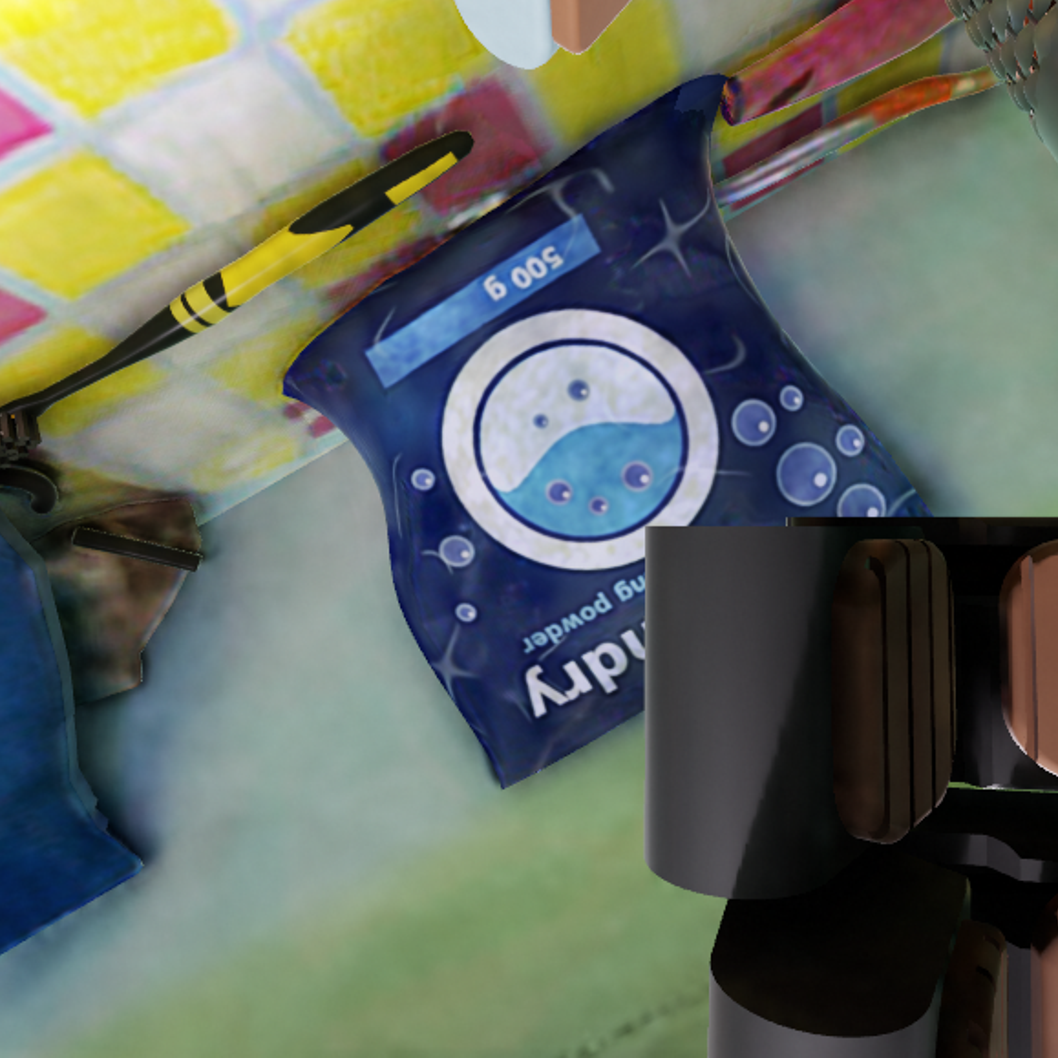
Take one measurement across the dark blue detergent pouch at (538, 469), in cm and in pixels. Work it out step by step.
Physical size ≈ 15.7 cm
Edges: (389, 557), (781, 328)
Size in the image = sqrt((781 - 389)^2 + (557 - 328)^2) = 454 px
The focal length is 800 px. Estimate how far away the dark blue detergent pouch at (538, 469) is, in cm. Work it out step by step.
Distance = focal length * physical size / size in the image = 800 * 15.7 / 454 = 27.7 cm
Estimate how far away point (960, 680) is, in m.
0.064
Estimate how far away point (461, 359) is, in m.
0.253
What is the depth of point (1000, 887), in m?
0.063
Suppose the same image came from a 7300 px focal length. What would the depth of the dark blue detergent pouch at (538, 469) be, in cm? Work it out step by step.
Distance = focal length * physical size / size in the image = 7300 * 15.7 / 454 = 252.4 cm
